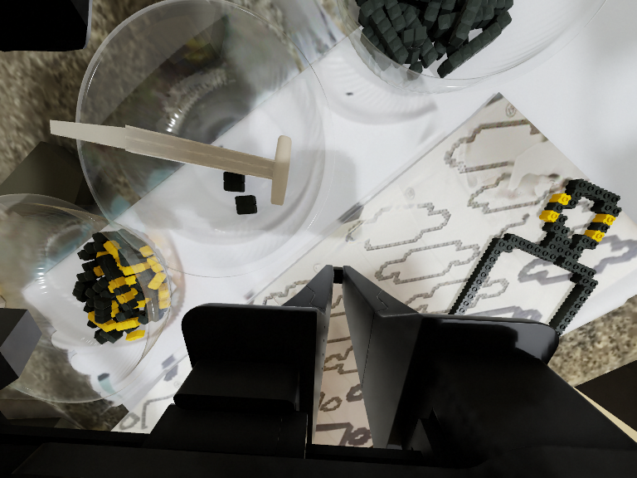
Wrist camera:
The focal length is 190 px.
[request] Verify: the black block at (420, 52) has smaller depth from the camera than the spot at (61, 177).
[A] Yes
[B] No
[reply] A
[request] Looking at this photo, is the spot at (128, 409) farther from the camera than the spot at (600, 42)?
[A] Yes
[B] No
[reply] A
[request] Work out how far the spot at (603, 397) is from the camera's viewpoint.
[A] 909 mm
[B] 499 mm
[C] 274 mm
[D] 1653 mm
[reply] C
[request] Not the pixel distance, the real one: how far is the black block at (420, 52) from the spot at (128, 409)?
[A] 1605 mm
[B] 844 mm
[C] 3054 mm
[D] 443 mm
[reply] D
